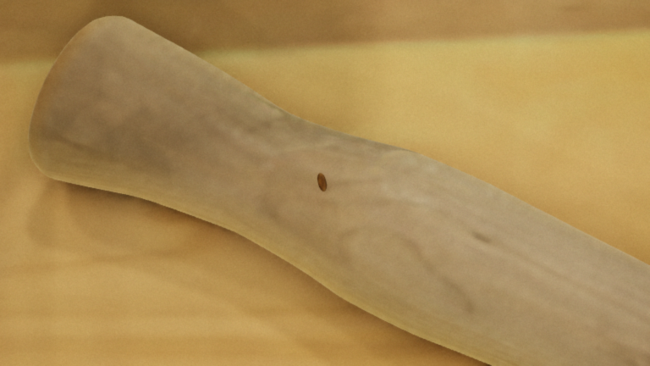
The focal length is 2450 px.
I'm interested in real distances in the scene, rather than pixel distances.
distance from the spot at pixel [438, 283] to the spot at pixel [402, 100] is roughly 75 mm
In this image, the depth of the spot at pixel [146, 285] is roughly 591 mm.
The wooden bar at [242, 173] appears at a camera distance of 566 mm.
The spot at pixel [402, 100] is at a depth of 612 mm.
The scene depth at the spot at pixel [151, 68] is 573 mm.
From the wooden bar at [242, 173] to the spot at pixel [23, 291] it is 66 mm.
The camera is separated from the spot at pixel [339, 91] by 614 mm.
